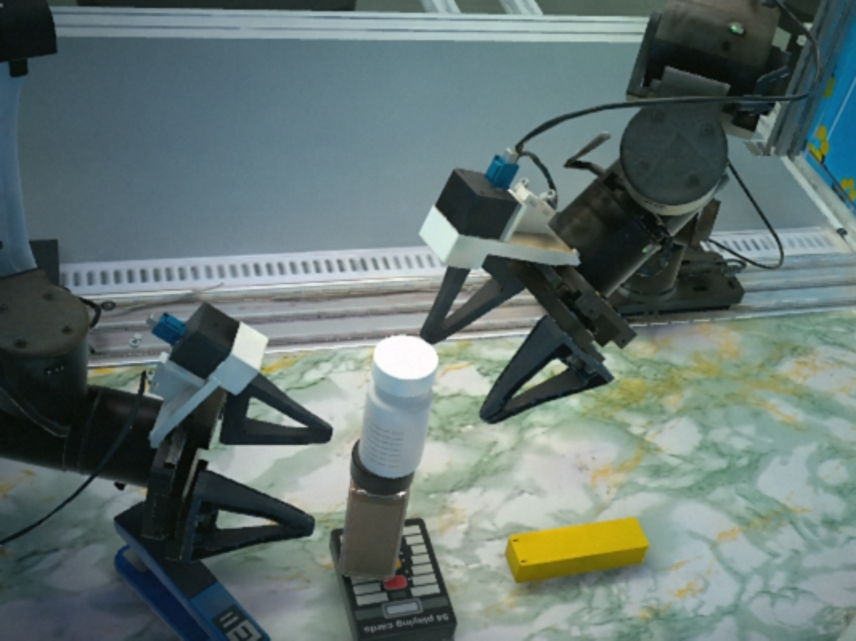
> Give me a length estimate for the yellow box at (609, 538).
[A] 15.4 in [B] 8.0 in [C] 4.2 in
[C] 4.2 in
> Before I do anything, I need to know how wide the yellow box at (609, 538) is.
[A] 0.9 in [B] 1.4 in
[B] 1.4 in
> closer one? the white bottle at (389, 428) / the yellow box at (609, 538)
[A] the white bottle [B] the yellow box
[A] the white bottle
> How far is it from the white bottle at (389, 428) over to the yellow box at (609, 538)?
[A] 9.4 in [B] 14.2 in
[A] 9.4 in
